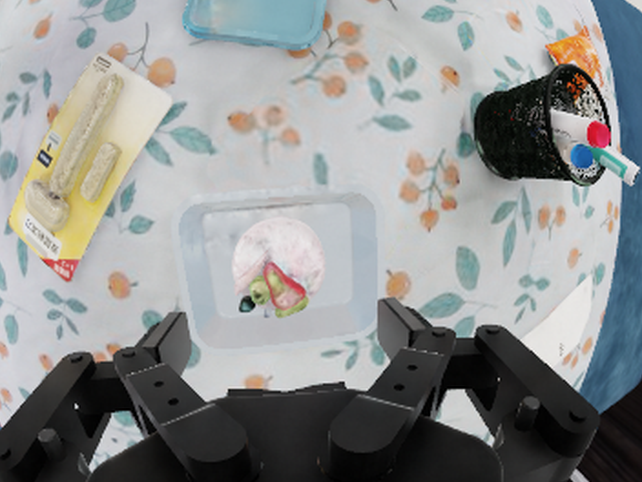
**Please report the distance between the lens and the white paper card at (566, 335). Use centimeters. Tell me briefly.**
I'd estimate 32.4 centimetres.

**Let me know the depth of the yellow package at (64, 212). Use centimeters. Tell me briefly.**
21.2 centimetres or so.

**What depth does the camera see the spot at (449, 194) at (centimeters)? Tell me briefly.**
Depth: 26.6 centimetres.

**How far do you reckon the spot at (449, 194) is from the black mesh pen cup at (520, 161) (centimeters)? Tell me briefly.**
~7.0 centimetres

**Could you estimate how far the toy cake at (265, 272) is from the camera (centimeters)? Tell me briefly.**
21.3 centimetres, roughly.

